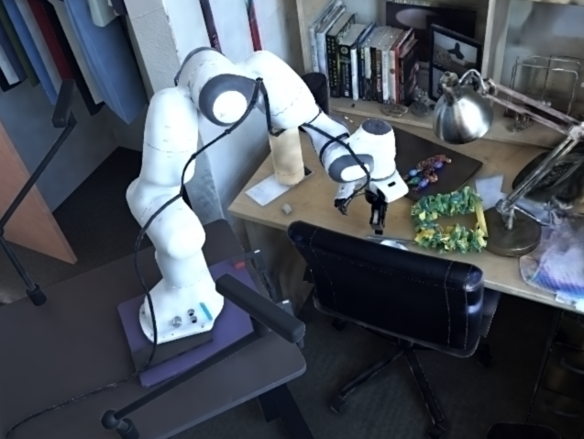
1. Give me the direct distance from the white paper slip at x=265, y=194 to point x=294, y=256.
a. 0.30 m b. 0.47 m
b
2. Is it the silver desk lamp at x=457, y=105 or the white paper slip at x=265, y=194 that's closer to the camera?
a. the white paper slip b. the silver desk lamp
b
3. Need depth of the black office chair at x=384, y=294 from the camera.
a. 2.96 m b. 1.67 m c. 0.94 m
b
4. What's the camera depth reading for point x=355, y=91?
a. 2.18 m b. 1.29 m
a
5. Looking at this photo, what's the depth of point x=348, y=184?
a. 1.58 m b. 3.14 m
a
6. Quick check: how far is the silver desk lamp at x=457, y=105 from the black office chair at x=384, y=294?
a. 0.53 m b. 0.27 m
a
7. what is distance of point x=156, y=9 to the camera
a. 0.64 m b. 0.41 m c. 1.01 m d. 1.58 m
d
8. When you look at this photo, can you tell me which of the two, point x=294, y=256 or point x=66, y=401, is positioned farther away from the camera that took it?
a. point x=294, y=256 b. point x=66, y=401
a
